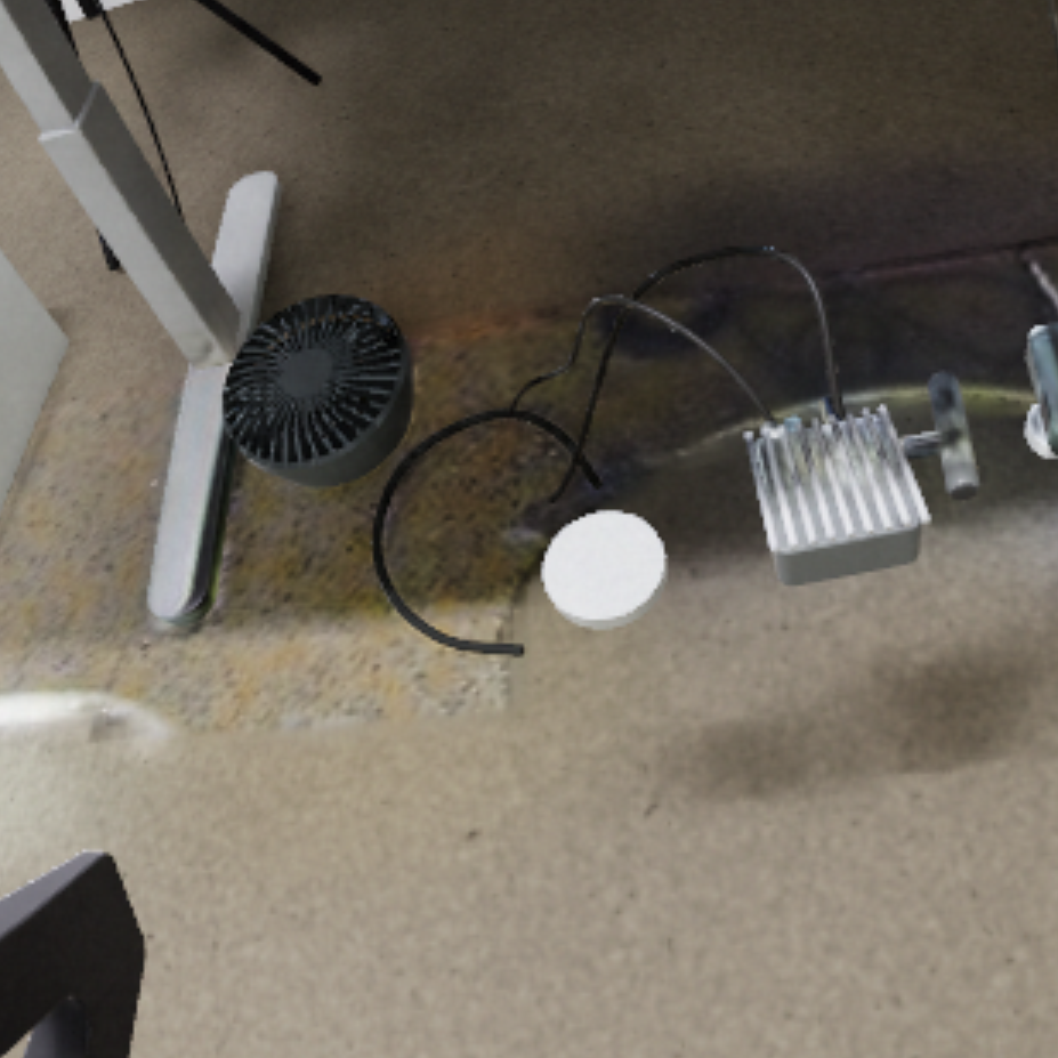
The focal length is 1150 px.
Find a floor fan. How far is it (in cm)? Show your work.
Position in the image: (357, 409)
Endpoints: (253, 462), (393, 322)
Size in pixels = √((393 − 253)² + (462 − 322)²) = 198 px
True size ≈ 20.0 cm
Distance from the camera = focal length × true size ÷ size in pixels = 1150 × 20.0 ÷ 198 = 116.2 cm
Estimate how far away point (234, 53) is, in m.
1.750
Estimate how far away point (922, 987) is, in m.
0.751
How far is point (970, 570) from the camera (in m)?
0.946
